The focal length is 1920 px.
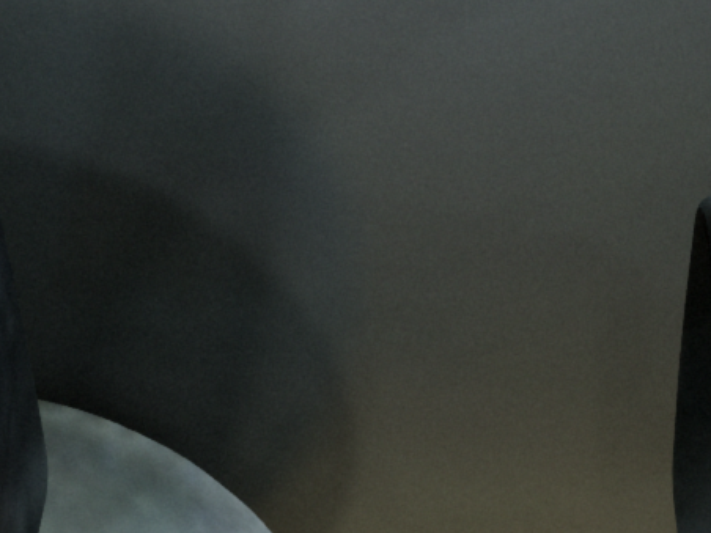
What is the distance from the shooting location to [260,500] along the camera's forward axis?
356mm

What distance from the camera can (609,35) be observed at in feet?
0.93

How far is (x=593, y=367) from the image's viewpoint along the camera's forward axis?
1.094 ft

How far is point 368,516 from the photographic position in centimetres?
36.1

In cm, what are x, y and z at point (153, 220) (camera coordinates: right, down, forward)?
(-3.2, -0.7, 30.7)

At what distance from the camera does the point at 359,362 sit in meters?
0.33

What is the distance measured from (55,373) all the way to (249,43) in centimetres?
7.9

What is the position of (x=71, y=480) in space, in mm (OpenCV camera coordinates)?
(-41, 31, 283)

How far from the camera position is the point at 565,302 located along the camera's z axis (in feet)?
1.06

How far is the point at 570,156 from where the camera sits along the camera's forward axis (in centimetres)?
30.0

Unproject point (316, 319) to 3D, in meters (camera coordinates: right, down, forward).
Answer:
(-0.006, 0.009, 0.324)

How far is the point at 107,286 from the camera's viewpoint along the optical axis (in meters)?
0.32

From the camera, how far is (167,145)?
0.971 ft
